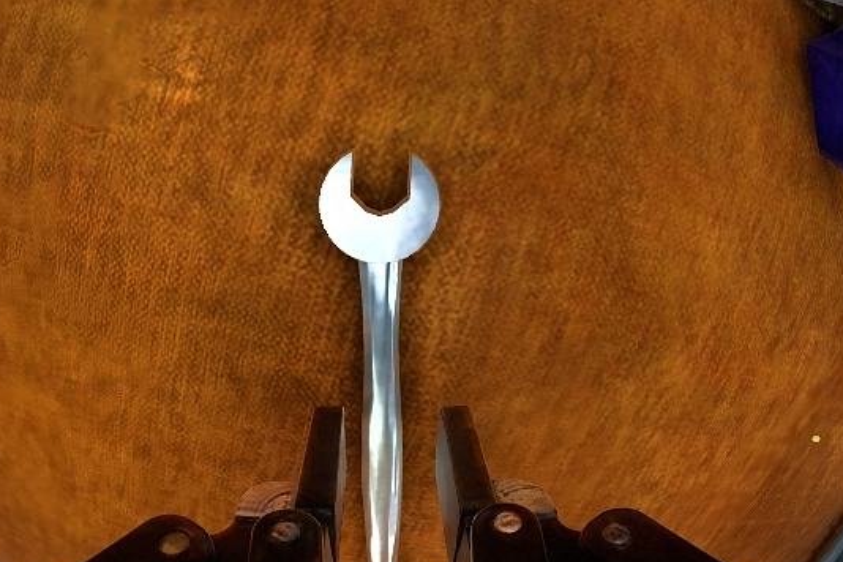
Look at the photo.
Which is nearer to the fingers' tips: the spot at pixel (662, 251) or the silver combination wrench? The silver combination wrench
How far should the hand move laterally to line up with the spot at pixel (21, 19)? Left: 0.10 m
Which way, up or down in the wrist camera picture, should the jaws move so they point straight at the spot at pixel (21, 19)? Up
How far does the arm still need to advance before the fingertips are even with the spot at pixel (21, 19)? 0.02 m
